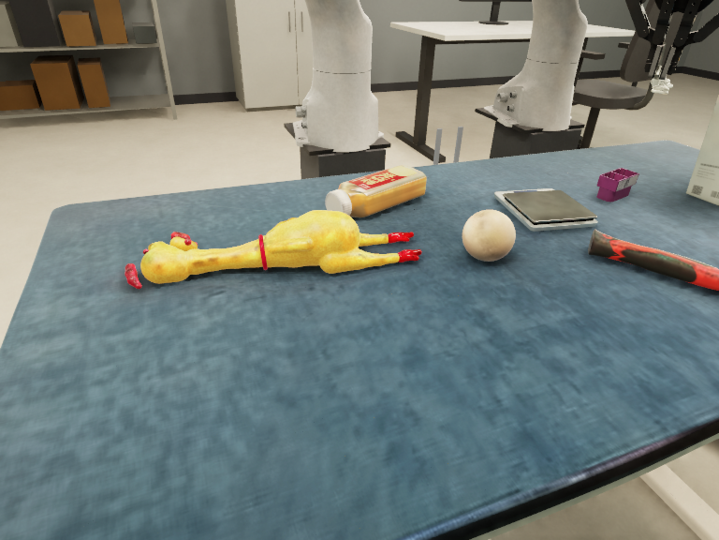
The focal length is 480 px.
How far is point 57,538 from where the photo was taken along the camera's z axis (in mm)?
294

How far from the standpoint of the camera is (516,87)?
109.7 cm

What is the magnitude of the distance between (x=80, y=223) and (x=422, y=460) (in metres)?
0.56

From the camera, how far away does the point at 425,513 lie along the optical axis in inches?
12.35

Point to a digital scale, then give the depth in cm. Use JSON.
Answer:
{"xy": [541, 213], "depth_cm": 67.1}

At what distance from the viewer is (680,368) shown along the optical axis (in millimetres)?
435

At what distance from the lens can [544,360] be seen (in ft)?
1.45

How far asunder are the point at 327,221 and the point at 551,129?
2.505ft

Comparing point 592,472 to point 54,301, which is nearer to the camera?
point 592,472

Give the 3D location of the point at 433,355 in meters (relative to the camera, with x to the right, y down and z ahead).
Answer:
(0.069, 0.080, 0.442)

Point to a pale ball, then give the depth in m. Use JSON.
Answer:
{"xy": [484, 229], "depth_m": 0.556}

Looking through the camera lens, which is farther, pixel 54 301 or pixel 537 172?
pixel 537 172

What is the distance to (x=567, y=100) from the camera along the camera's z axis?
106.9cm

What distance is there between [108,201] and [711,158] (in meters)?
0.93

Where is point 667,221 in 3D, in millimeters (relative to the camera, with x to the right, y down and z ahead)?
(451, -71, 697)

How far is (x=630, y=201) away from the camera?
758 mm

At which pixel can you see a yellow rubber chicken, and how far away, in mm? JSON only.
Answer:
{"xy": [323, 241], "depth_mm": 535}

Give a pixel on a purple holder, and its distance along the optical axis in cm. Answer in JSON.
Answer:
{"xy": [608, 182], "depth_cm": 74.1}

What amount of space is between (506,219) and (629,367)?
0.683 ft

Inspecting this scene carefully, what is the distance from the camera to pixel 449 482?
0.33m
